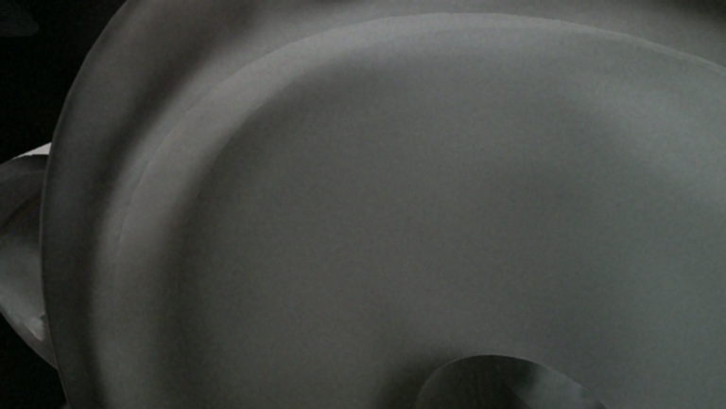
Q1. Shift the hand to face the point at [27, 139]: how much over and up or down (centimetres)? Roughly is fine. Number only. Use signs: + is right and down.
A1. (-6, -3)

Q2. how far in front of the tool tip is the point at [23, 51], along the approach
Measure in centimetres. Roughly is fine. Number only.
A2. 9

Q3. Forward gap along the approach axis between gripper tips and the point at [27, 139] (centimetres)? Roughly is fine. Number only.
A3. 9

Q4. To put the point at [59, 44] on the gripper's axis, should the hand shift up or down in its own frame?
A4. up

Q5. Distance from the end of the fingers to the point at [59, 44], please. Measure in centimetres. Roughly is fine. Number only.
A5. 11

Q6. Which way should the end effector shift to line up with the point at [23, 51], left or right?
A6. left

